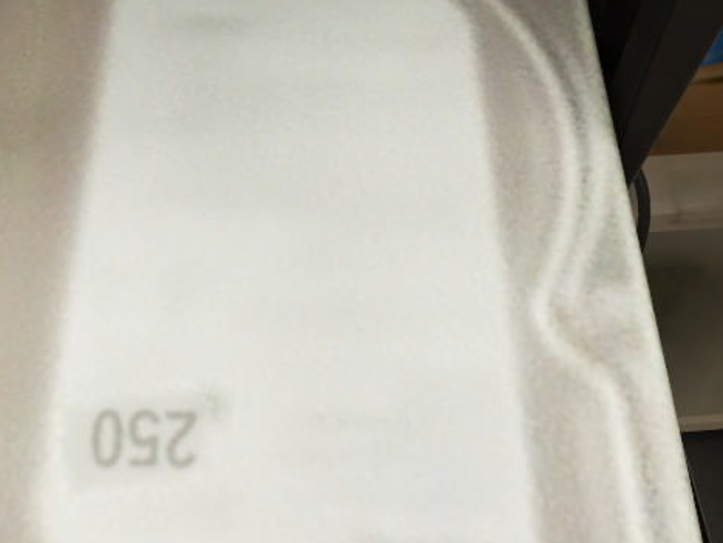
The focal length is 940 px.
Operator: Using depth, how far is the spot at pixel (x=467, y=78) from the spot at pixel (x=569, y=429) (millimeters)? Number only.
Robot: 53
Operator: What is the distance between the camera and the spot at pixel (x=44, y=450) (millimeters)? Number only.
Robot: 103
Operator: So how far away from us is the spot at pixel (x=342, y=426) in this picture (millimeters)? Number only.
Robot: 106
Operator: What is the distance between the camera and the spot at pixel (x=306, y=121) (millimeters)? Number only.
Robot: 129
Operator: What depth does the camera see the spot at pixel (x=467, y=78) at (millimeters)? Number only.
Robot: 134
